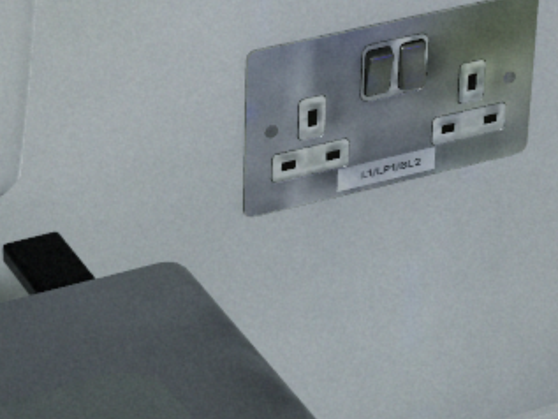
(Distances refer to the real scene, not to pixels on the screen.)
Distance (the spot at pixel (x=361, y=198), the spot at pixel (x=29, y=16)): 0.31 meters
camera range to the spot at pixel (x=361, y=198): 1.32 meters
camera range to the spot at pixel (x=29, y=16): 1.05 meters
